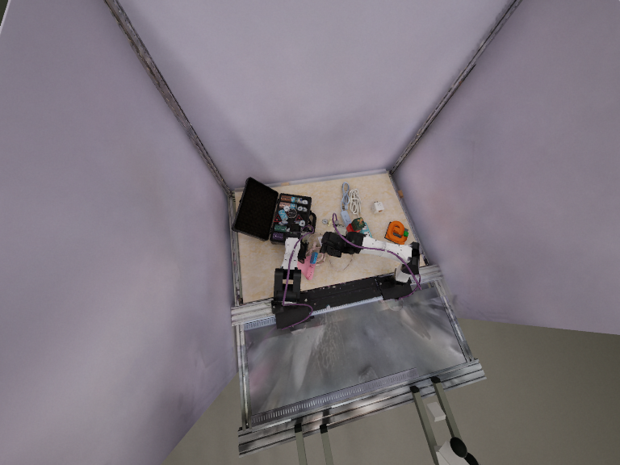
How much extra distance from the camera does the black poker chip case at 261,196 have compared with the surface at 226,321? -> 20.8 centimetres
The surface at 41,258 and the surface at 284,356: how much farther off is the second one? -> 65.5 centimetres
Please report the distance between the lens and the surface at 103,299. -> 35.0 centimetres
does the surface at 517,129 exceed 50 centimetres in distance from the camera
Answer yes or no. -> yes
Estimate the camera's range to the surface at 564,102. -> 56.0 centimetres
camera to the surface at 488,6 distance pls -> 62.8 centimetres
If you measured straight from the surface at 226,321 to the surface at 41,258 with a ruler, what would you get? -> 74.1 centimetres
